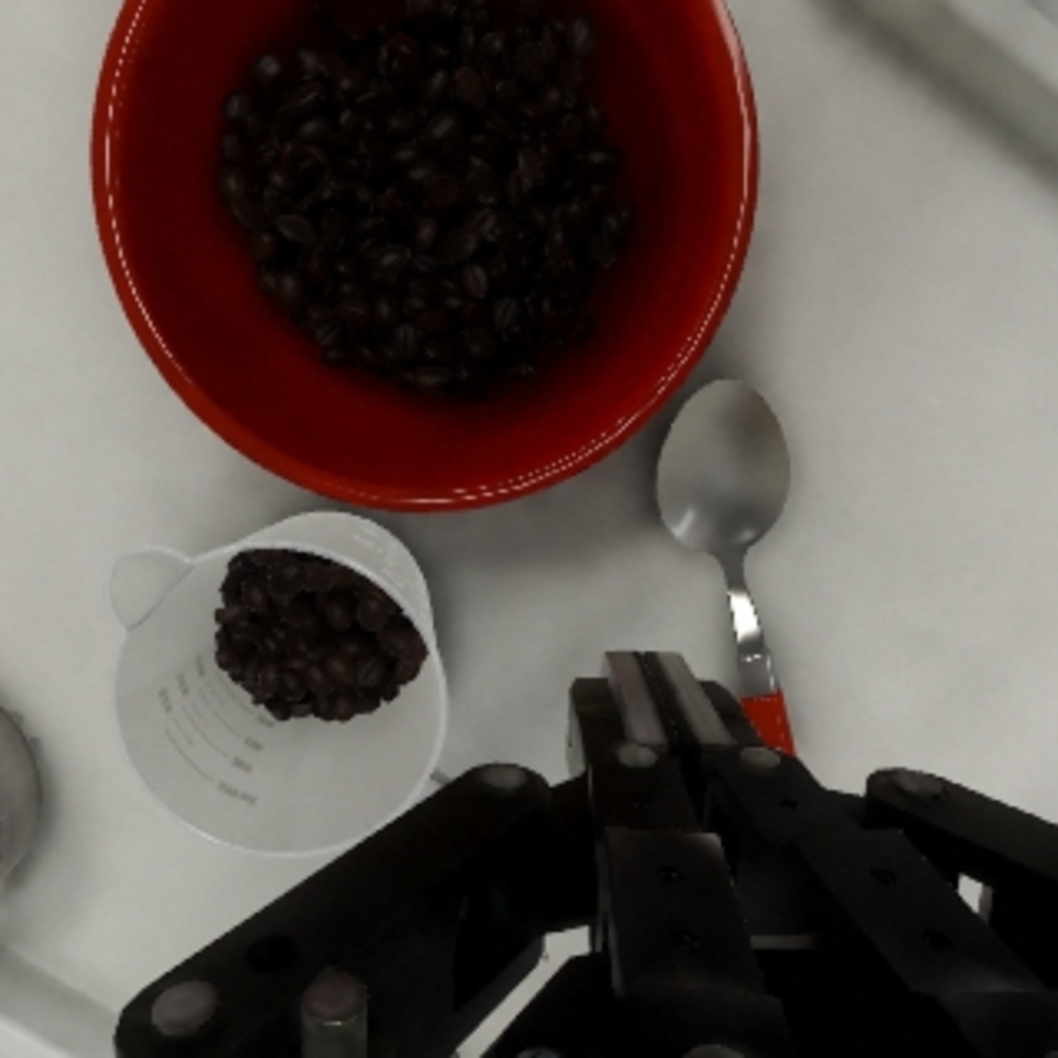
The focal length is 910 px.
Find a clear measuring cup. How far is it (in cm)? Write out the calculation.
Location: (233, 689)
Edges: (113, 723), (439, 659)
Span in pixels = √((439 − 113)² + (723 − 659)²) = 332 px
Actual span ≈ 9.6 cm
Depth = focal length × actual span ÷ span in pixels = 910 × 9.6 ÷ 332 = 26.3 cm
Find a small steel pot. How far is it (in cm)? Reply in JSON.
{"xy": [8, 768], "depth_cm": 29.7}
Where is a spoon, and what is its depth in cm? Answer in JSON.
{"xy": [699, 467], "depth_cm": 28.2}
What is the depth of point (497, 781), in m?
0.11
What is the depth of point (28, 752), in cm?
31.0
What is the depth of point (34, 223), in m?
0.28
